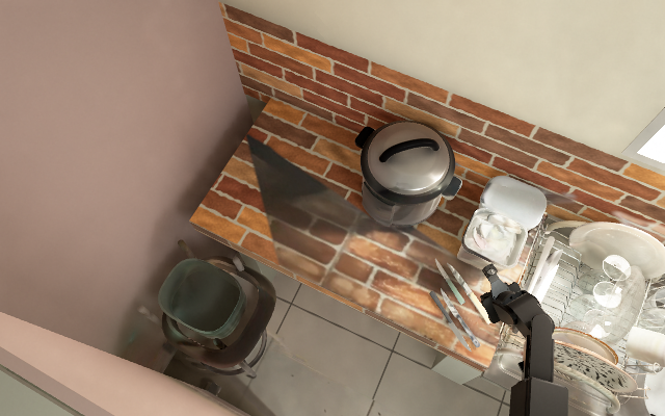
1. From this vantage point, how far off is the plastic storage tub @ (520, 243) in m? Roughly is fine.
1.4 m
2. Which of the wire dish rack @ (582, 378) or point (240, 326) is the shorter distance from the camera?
The wire dish rack @ (582, 378)
3. Can you tell how far the clear dish @ (627, 290) is from the camera in m? Roughly is fine.
1.3 m
4. The cooking pot @ (426, 165) or point (213, 269), which one's closer?
The cooking pot @ (426, 165)
5. What distance separates the cooking pot @ (426, 165) from the clear dish @ (627, 290) in m? Roughly is fine.
0.6 m
6. Point (560, 375) is how far from the camera in m? Roughly is fine.
1.5 m
